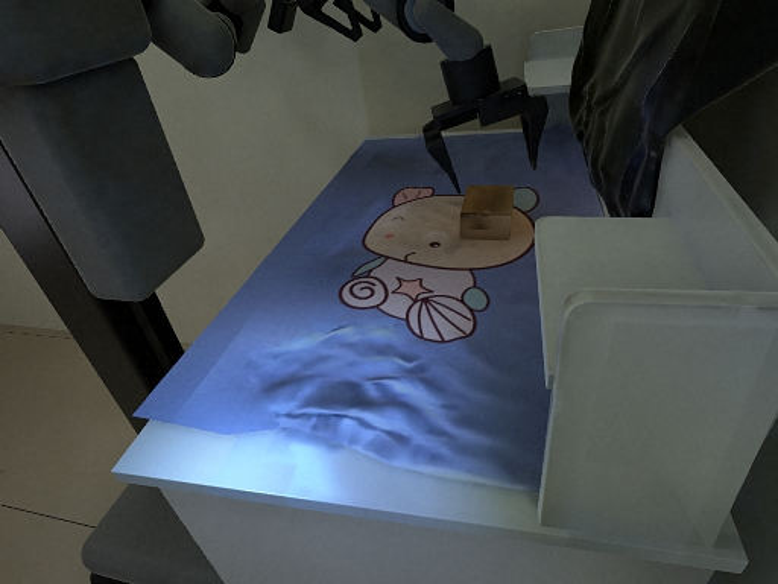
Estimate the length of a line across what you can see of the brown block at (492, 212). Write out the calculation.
Actual size ≈ 6.1 cm
Opposite edges: (460, 212), (512, 212)
Apparent size = 512 − 460 = 52 px
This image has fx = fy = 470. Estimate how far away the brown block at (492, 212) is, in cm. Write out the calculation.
Distance = focal length × actual size ÷ apparent size = 470 × 6.1 ÷ 52 = 55.1 cm
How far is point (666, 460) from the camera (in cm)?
24.7
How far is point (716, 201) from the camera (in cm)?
27.4
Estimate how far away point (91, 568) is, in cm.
88.7
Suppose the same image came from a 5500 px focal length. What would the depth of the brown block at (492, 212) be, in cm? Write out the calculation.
Distance = focal length × actual size ÷ apparent size = 5500 × 6.1 ÷ 52 = 645.2 cm
